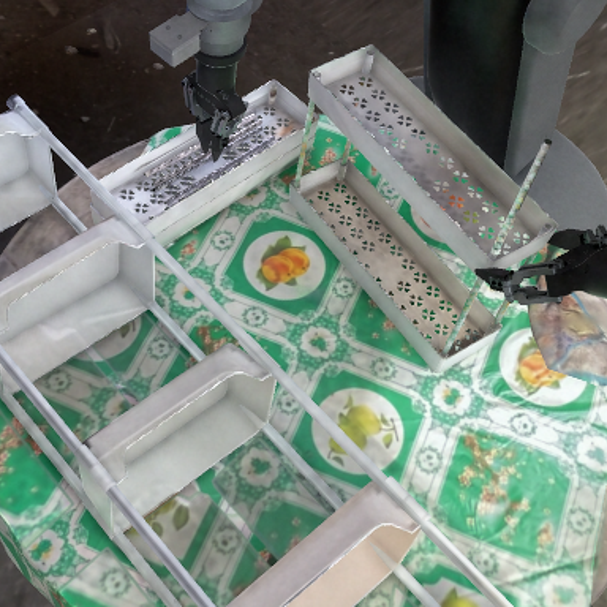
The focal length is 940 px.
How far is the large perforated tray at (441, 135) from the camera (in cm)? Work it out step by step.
Physical span ≈ 10.8 cm
Opposite edges: (396, 189), (458, 127)
Span in pixels = √((458 − 396)² + (189 − 127)²) = 88 px
Depth = focal length × physical span ÷ span in pixels = 940 × 10.8 ÷ 88 = 115.4 cm
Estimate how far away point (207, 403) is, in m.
1.128
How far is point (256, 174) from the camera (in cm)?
132.0
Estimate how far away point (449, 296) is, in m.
1.253
